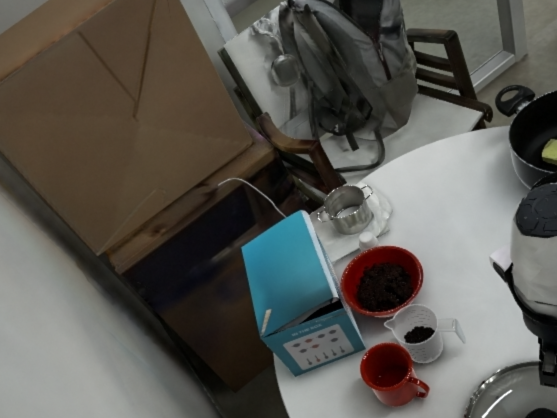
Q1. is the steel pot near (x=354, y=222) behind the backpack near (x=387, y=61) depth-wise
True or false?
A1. false

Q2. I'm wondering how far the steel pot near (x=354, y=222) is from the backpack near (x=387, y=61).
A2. 0.56 m

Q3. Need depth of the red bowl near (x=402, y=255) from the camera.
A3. 1.25 m

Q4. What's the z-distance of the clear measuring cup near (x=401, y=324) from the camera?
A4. 1.14 m

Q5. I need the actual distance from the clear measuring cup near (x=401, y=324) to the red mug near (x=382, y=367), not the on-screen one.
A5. 0.09 m

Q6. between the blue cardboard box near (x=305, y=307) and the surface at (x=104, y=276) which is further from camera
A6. the surface at (x=104, y=276)

